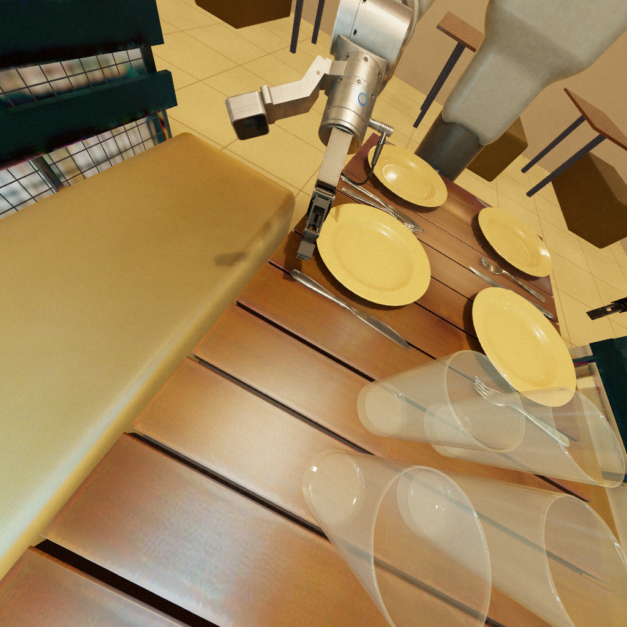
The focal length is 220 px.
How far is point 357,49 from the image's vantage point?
0.241 m

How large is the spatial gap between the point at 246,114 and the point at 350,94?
11.8cm

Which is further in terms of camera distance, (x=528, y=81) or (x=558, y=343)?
(x=528, y=81)

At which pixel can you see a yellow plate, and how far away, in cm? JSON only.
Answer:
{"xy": [376, 238], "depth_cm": 44.0}

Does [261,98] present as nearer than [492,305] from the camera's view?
Yes

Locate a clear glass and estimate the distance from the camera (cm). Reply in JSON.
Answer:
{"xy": [414, 510], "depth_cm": 17.3}

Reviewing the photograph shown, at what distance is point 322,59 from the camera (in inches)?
9.81

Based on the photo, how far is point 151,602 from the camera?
17.9 centimetres

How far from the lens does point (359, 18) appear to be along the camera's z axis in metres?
0.237

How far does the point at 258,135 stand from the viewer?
0.940 feet

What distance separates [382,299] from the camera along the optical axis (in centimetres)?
35.3

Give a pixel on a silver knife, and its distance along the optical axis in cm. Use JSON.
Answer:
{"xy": [315, 287], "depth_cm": 34.6}

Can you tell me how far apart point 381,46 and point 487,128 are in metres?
0.551

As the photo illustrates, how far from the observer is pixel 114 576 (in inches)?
7.21

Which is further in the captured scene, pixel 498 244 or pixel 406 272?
pixel 498 244

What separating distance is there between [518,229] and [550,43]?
36.8 centimetres

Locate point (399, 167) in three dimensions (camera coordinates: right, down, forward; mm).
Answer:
(230, -391, 594)

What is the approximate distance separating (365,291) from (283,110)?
25.5 cm

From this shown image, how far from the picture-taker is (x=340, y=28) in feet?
0.800

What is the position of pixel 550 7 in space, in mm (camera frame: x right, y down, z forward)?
(453, -584, 424)
